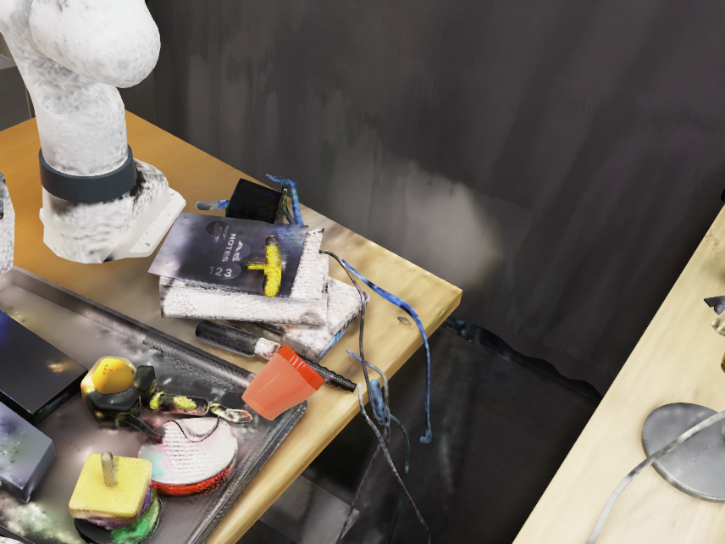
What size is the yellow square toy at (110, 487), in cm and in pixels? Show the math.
True span ≈ 7.1 cm
Opposite edges: (77, 481), (145, 495)
Span in pixels = √((145 − 77)² + (495 − 481)²) = 69 px
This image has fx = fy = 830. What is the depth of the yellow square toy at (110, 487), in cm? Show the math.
Distance = focal length × true span / span in pixels = 830 × 7.1 / 69 = 85.4 cm
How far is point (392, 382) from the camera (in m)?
2.098
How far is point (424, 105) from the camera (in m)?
1.968
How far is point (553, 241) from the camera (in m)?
1.975
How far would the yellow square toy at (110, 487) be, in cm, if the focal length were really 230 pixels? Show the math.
Distance = focal length × true span / span in pixels = 230 × 7.1 / 69 = 23.7 cm
